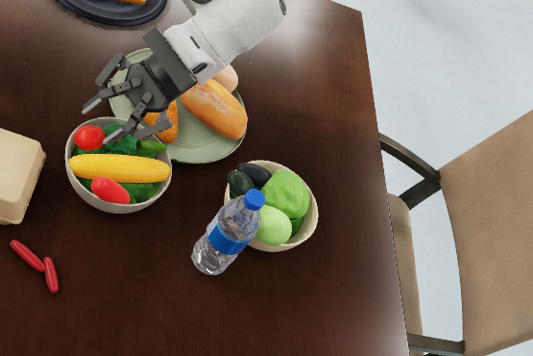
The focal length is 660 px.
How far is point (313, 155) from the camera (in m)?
1.316
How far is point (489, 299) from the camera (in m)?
1.467
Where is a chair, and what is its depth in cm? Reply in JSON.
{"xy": [504, 290], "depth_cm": 144.3}
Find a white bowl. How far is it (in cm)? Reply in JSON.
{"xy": [103, 124], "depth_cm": 107.7}
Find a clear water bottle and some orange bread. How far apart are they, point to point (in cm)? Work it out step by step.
Clear water bottle: pixel (230, 233), depth ≈ 96.3 cm
Orange bread: pixel (219, 116), depth ≈ 118.9 cm
Difference in the image plane ≈ 21.0 cm
Depth difference = 118.9 - 96.3 = 22.6 cm
Total distance = √(difference in the image plane² + depth difference²) = √(21.0² + 22.6²) = 30.9 cm
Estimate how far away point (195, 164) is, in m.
1.166
